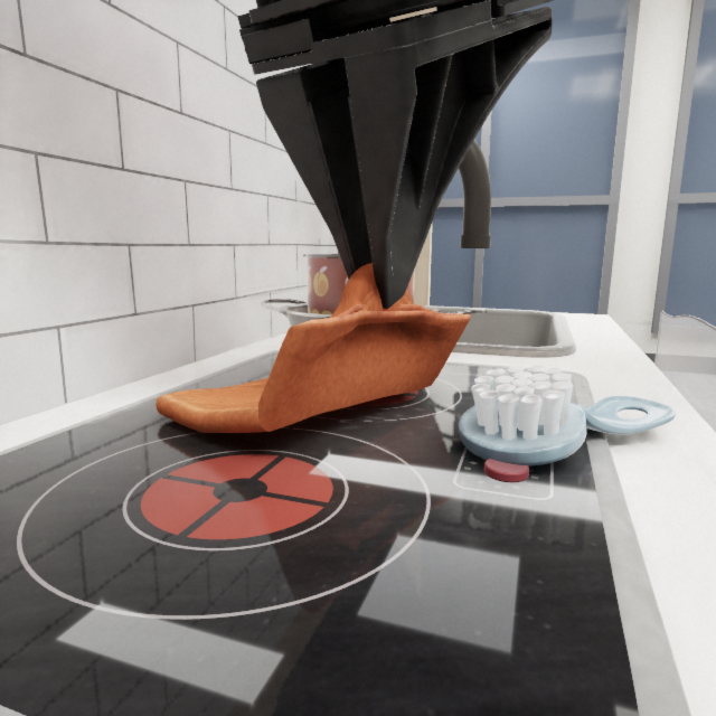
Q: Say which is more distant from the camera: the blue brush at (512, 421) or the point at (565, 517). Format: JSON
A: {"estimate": "blue brush at (512, 421)"}
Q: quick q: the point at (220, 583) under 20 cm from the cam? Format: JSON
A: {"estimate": true}
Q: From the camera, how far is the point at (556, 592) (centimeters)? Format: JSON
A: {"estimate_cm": 11}
